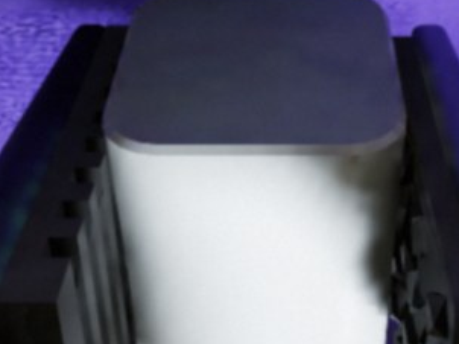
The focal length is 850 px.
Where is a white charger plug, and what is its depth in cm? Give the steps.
Pixel: (253, 175)
Opposite edges: (117, 203), (398, 203)
Span in pixels = 398 - 117 = 281 px
True span ≈ 2.3 cm
Depth = focal length × true span / span in pixels = 850 × 2.3 / 281 = 7.0 cm
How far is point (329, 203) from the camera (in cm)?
6.9
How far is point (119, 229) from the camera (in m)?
0.07
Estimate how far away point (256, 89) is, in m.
0.07
